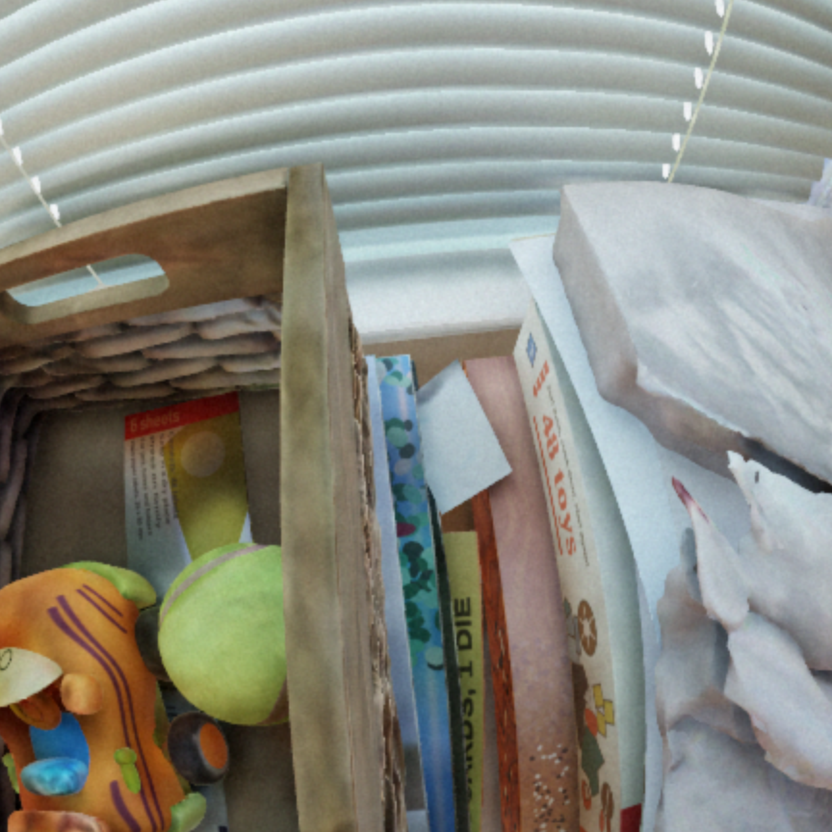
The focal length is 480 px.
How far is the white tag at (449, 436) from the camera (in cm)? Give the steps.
Actual span ≈ 3.3 cm
Opposite edges: (424, 449), (486, 418)
Apparent span = sqrt((486 - 424)^2 + (449 - 418)^2) = 69 px
Depth = focal length * actual span / apparent span = 480 * 3.3 / 69 = 23.0 cm
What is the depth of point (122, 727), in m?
0.12
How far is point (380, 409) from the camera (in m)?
0.22
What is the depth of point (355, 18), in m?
0.14
